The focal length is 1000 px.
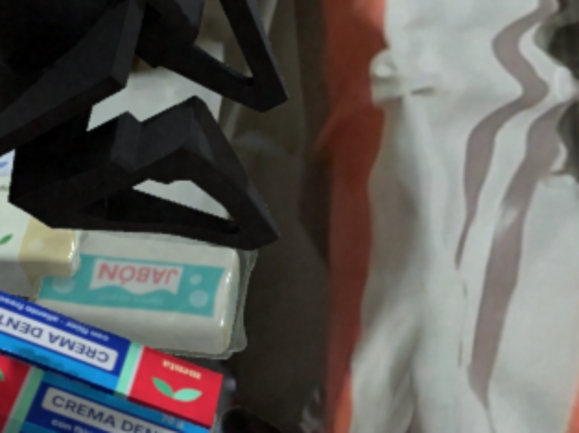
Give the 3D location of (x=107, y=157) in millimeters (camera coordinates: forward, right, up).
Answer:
(296, -53, 17)

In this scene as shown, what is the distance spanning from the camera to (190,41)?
311 millimetres

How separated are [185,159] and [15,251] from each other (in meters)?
0.274

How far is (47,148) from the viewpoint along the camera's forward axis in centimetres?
31.6

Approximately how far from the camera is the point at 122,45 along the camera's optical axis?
0.281 m

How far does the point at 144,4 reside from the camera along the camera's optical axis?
0.295 meters

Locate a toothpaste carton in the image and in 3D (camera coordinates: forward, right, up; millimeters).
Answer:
(63,432), at (485, -107, -102)

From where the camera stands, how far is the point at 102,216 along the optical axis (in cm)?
32.2

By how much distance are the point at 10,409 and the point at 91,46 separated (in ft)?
0.817

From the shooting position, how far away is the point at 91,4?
294 mm

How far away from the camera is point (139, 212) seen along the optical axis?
333 millimetres

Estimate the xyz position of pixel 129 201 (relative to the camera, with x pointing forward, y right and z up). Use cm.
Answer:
(33.3, -5.3, 0.5)

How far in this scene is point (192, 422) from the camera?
52.3 cm
